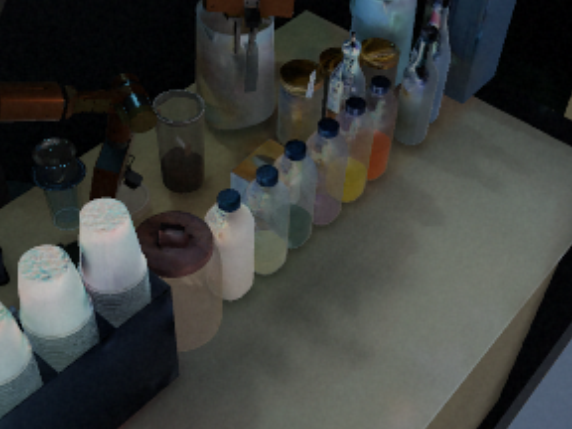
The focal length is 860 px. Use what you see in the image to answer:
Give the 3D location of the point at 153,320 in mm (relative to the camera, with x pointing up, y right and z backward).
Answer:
(-157, -194, -1292)

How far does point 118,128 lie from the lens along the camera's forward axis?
4.961 ft

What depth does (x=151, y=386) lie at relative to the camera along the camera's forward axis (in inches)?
55.07

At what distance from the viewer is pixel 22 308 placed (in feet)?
3.764

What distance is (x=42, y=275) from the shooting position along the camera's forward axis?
1.104m

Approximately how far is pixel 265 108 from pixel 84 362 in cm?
81.6

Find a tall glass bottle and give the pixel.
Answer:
(412, 102)

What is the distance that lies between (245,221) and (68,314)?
1.260 ft

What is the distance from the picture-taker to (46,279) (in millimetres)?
1100

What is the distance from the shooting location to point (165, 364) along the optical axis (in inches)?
54.95

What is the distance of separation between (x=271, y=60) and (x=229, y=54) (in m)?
0.104

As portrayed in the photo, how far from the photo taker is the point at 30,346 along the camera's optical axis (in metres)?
1.146

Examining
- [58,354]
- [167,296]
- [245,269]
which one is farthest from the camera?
[245,269]

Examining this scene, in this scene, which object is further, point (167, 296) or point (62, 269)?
point (167, 296)

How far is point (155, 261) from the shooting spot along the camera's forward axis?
4.405 ft

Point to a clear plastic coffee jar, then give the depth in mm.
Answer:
(173, 143), 1637 mm

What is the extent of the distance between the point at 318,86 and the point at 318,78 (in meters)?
0.018

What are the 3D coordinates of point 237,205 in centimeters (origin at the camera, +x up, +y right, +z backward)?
(1.4, -7.8, -141.6)
